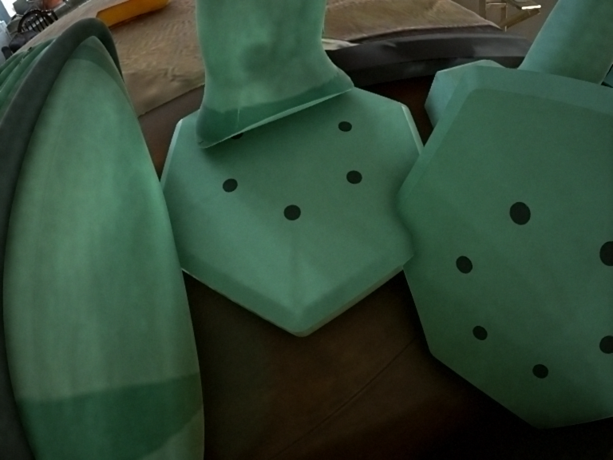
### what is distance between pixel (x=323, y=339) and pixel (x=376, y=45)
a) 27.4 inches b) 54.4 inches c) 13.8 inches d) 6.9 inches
d

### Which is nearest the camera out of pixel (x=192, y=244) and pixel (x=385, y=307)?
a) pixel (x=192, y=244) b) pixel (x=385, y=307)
a

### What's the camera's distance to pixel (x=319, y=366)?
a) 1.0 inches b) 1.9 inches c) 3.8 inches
c

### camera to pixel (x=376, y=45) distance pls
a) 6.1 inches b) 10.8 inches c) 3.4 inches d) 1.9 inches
a

